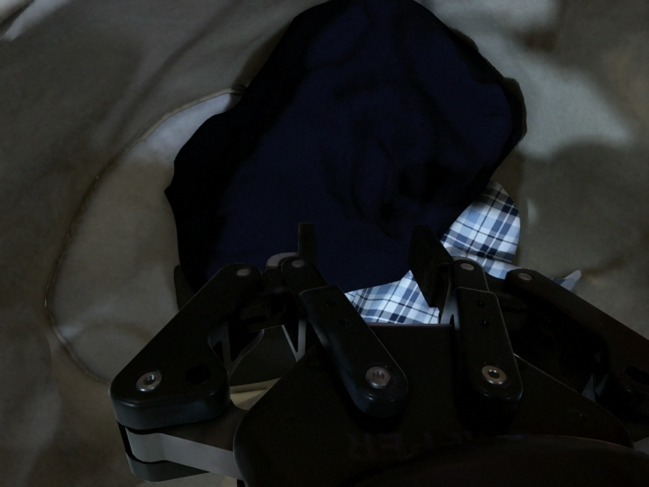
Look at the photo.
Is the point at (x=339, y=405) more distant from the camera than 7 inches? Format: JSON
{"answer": false}

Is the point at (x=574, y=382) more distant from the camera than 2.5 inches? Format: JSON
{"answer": true}

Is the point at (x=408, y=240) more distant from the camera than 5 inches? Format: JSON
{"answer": true}

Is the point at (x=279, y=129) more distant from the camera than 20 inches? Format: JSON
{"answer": false}

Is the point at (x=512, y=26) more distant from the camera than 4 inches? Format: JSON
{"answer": true}

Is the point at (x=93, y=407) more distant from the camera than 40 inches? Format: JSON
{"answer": false}

